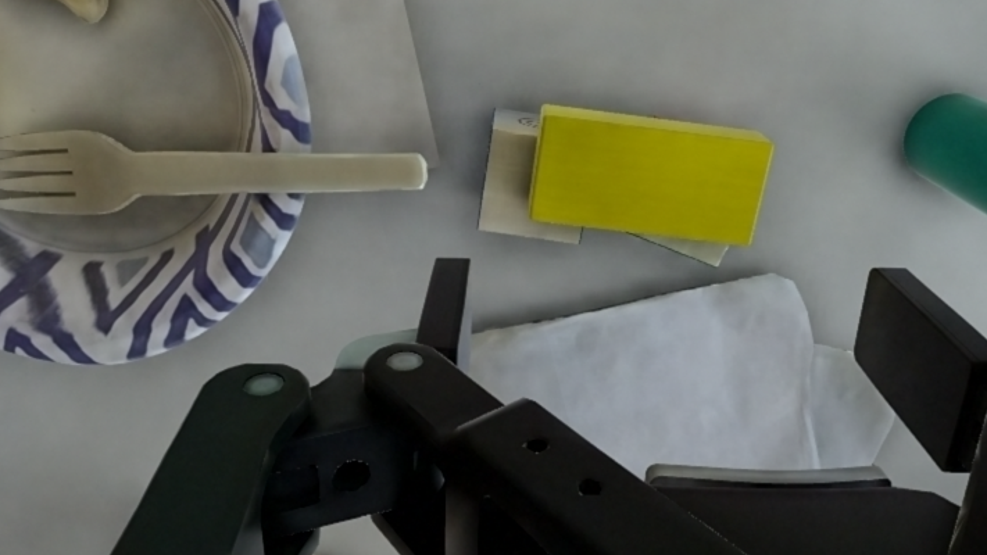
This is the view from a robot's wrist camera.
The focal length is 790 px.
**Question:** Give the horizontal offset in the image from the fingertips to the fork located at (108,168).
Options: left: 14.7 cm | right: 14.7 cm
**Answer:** left: 14.7 cm

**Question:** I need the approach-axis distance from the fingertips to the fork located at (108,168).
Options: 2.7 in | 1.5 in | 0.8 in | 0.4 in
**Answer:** 2.7 in

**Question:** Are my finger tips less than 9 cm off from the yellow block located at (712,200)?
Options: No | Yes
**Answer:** Yes

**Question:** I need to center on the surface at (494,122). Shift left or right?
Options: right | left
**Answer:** left

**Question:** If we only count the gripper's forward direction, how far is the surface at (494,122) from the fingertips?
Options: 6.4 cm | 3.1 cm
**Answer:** 6.4 cm

